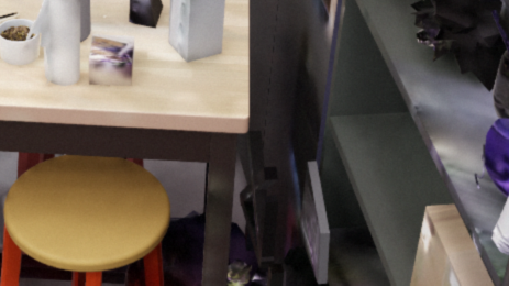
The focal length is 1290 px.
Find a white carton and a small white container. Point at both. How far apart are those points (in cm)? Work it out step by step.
White carton: at (206, 7), depth ≈ 241.4 cm
Small white container: at (31, 54), depth ≈ 244.3 cm
Difference in the image plane ≈ 34.1 cm
Depth difference = 244.3 - 241.4 = 2.9 cm
Total distance = sqrt(difference in the image plane^2 + depth difference^2) = sqrt(34.1^2 + 2.9^2) = 34.2 cm
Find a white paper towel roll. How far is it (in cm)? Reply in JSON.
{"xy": [65, 17], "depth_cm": 231.2}
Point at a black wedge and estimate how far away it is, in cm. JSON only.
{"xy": [150, 12], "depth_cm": 255.0}
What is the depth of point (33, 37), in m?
2.43
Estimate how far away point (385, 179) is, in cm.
250.9
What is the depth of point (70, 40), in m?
2.35
